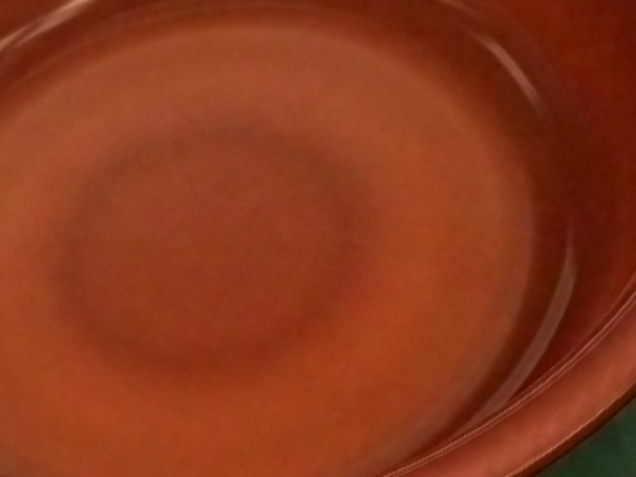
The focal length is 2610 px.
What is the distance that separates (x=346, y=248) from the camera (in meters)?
0.361

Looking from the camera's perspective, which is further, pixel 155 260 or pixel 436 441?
pixel 155 260

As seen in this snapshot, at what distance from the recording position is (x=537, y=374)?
341 millimetres

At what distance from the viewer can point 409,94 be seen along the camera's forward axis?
0.376m

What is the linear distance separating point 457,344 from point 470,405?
10mm

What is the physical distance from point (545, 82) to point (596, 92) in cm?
1.1

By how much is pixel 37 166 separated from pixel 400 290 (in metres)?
0.059

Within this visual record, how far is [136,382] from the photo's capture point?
0.352 meters

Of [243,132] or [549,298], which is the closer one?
[549,298]

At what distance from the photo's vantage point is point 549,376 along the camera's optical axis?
0.293m

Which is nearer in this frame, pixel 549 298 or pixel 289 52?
pixel 549 298

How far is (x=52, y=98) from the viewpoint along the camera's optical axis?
384 millimetres

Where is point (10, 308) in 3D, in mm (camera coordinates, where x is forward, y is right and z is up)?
(362, -43, -10)

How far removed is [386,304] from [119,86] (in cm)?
5.8

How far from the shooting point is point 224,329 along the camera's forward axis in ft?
1.166

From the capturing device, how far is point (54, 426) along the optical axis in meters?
0.349

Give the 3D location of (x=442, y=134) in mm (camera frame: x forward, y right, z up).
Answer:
(371, 18, 15)

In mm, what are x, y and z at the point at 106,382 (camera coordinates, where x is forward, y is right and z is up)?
(353, -29, -20)

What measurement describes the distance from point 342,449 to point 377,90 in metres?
0.061

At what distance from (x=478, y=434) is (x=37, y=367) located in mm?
87

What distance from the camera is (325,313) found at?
13.97 inches
